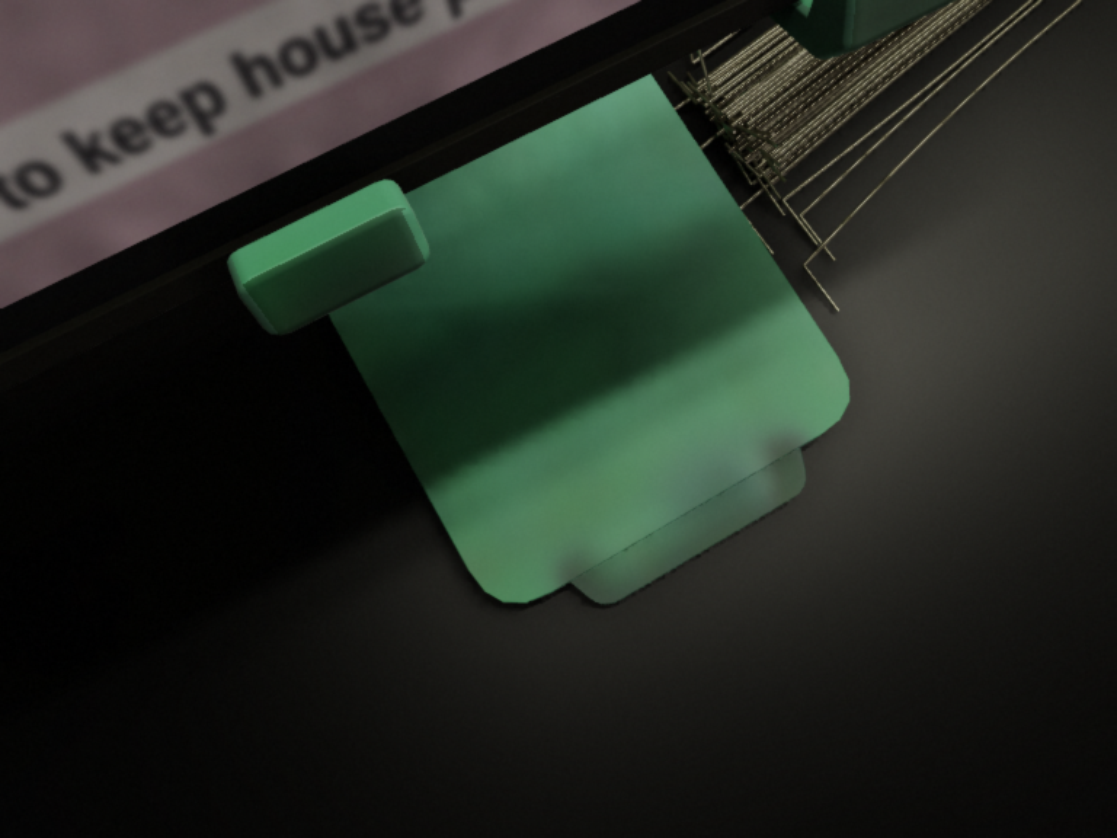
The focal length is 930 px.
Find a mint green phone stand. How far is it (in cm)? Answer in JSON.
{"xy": [562, 428], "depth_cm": 14.0}
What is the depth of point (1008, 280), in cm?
14.9
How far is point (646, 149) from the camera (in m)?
0.15
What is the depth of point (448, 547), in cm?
14.1
